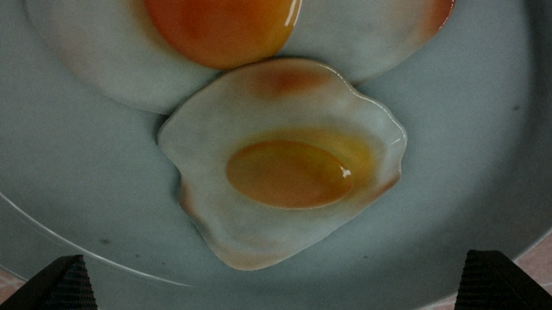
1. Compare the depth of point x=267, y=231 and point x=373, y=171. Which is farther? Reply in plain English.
That's point x=267, y=231.
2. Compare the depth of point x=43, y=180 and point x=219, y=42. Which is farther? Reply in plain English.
That's point x=43, y=180.
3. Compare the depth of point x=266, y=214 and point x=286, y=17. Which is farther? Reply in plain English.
That's point x=266, y=214.
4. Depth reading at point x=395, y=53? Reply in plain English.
Its depth is about 116 mm.
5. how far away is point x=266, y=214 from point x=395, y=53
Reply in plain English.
I'd say 68 mm.
